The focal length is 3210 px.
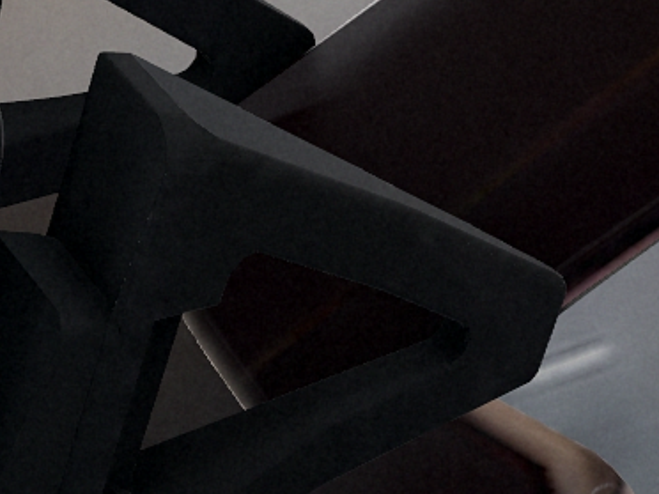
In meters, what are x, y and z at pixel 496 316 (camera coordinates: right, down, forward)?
(0.020, 0.008, 0.382)

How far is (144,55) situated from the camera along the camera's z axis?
546mm

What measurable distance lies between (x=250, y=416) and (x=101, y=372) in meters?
0.043

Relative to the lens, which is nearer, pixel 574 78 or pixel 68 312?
pixel 68 312

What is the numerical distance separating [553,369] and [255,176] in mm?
139

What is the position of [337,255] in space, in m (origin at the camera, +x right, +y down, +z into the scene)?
(0.001, 0.001, 0.356)

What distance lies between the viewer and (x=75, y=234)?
34.2 centimetres

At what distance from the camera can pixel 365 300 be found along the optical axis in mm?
399

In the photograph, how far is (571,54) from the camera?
417mm

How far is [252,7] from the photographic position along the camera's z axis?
0.432 meters

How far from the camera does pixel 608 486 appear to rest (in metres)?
0.431

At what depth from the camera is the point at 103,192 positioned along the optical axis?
0.337 meters

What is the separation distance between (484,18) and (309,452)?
8.1 centimetres

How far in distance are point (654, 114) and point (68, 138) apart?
0.081m

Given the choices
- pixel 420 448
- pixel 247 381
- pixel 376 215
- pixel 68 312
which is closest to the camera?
pixel 68 312

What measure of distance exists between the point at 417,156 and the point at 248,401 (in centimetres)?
4.1

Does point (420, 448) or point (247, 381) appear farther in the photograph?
point (420, 448)

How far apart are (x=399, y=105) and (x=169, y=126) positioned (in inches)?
3.87

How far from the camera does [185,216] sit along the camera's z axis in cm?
33.0

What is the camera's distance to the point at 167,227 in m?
0.329

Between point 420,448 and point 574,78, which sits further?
point 420,448

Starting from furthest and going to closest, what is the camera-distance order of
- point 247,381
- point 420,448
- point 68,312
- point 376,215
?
1. point 420,448
2. point 247,381
3. point 376,215
4. point 68,312

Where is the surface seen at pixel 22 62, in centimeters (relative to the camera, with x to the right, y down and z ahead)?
(-5.3, -3.2, 55.7)
